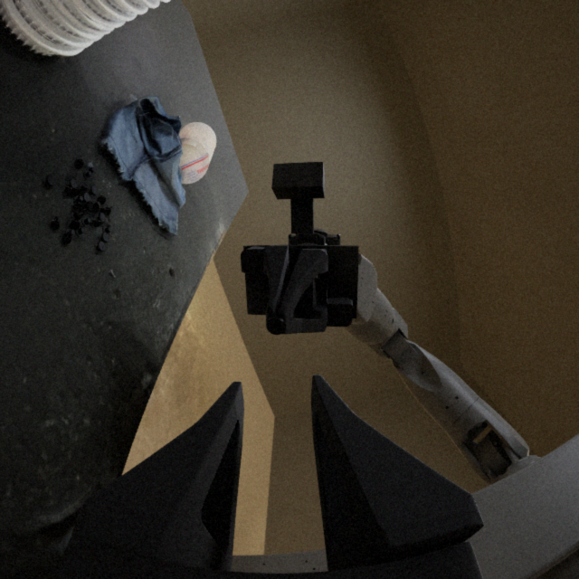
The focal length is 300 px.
From where the picture was taken, the spot at pixel 368,308 is about 450 millimeters away.
From where the picture was taken, the spot at pixel 194,175 is about 477 millimeters away.
From where the picture was taken, the spot at pixel 133,118 is about 339 millimeters away.
From where the picture was taken, the white bottle at 192,136 is about 450 millimeters away.
From where the picture was taken, the blue denim rag at 145,147 is about 368 millimeters away.
From where the picture was taken, the spot at pixel 512,467 is about 390 millimeters away.
Between the blue denim rag at 145,147 and the white bottle at 192,136, the distance is 109 millimeters.
